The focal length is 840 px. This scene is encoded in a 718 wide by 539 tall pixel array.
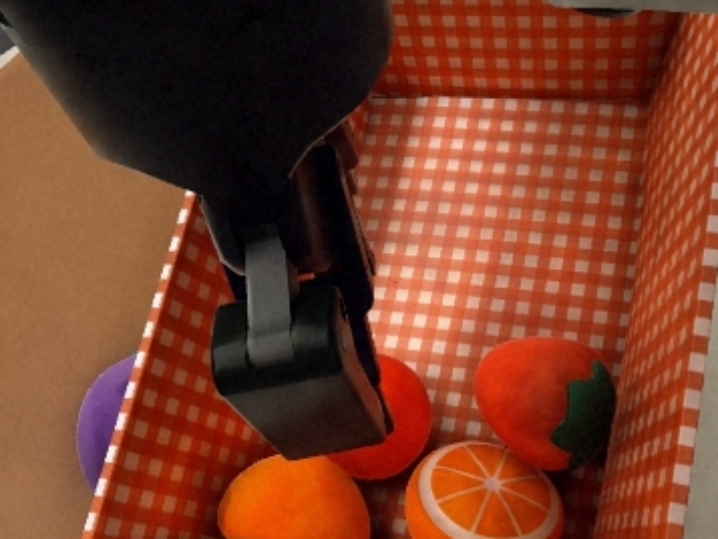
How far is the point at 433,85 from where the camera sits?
392mm

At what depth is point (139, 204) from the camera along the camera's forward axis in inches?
16.44

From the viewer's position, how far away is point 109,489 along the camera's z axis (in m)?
0.270

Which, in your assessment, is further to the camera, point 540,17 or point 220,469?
point 540,17

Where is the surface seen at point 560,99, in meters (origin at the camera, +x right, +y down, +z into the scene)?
(0.089, -0.075, 0.377)

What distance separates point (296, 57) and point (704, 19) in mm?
201

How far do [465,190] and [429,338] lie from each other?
7.0cm

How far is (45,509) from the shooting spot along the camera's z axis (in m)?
0.348

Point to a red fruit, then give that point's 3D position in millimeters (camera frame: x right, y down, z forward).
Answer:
[533, 377], at (61, 37, 288)

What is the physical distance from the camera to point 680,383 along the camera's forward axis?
23.2 centimetres

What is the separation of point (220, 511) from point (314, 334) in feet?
0.521

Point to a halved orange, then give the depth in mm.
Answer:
(507, 497), 284 mm

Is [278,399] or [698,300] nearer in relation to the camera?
[278,399]

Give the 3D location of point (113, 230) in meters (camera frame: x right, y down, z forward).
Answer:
(-0.115, -0.018, 0.407)

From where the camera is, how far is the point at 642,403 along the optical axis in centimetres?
26.9

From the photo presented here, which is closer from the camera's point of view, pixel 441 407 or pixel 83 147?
pixel 441 407

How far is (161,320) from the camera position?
0.289 metres

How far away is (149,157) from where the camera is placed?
0.169 m

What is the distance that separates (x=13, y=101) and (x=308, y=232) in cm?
27.8
